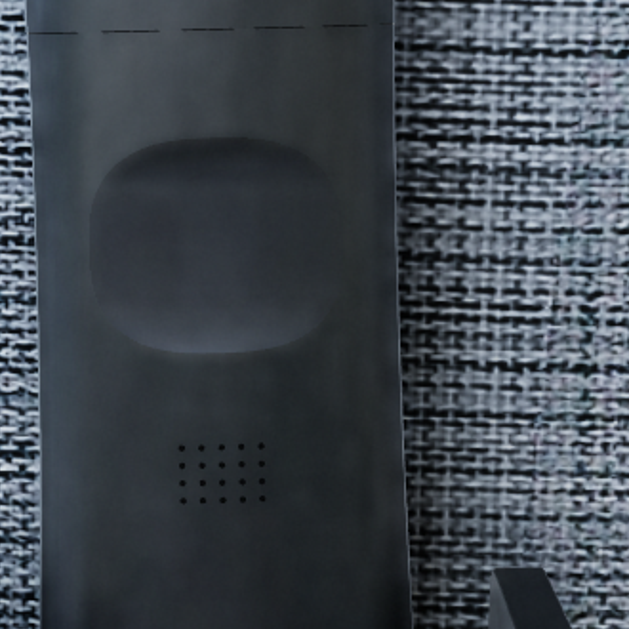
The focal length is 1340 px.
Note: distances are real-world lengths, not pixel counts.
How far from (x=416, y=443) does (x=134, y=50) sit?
0.07m

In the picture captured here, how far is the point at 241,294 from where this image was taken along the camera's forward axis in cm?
16.8

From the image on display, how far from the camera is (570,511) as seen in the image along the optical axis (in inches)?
8.06

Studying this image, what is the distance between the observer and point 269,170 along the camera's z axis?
165 mm

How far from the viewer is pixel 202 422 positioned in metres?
0.17

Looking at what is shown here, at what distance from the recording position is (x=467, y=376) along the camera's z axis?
0.20 meters

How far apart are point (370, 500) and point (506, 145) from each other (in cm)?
5.4

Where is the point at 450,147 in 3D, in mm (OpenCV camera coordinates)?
(19, -24, 191)

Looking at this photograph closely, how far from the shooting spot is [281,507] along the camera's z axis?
0.568 ft

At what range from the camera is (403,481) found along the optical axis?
181 millimetres

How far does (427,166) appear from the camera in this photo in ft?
0.63

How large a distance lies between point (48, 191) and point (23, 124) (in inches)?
0.91

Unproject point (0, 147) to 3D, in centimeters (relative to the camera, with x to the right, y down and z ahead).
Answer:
(-4.4, -2.3, 18.7)

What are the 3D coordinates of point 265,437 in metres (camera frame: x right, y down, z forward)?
(-0.006, 0.015, 0.171)

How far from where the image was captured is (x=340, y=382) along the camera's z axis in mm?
172
